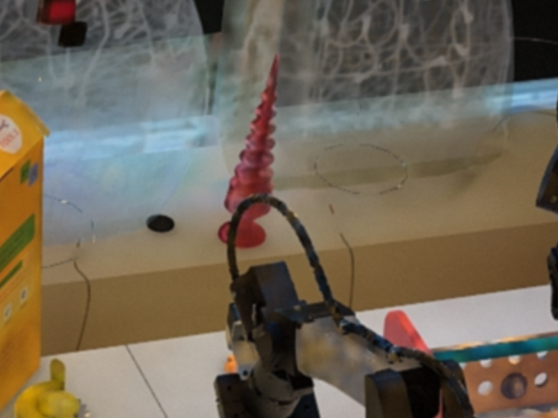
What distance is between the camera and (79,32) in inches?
165.73

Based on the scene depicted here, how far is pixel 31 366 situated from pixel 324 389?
331mm

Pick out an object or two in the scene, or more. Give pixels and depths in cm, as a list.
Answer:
- red spiral decoration [246,182]: 445.6 cm

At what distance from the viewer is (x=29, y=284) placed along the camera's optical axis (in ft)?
11.45

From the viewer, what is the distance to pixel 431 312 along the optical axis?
374.3 cm

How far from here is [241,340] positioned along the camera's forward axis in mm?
3310

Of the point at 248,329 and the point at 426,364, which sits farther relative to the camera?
the point at 248,329

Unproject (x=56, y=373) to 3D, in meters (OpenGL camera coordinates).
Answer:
(-0.244, -0.180, -3.493)

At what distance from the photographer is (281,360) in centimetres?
312.8

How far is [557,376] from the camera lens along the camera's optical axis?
11.735 ft

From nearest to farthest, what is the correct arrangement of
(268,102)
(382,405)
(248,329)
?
(382,405), (248,329), (268,102)

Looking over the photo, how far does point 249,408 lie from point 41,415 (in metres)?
0.30

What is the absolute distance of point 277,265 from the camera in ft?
10.52

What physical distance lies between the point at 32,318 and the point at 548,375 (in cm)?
58.1

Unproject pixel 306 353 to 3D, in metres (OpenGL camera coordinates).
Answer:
(0.027, -0.140, -3.081)

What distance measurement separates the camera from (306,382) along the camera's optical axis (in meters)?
3.17

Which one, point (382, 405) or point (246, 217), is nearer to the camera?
point (382, 405)

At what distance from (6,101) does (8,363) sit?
0.30 m
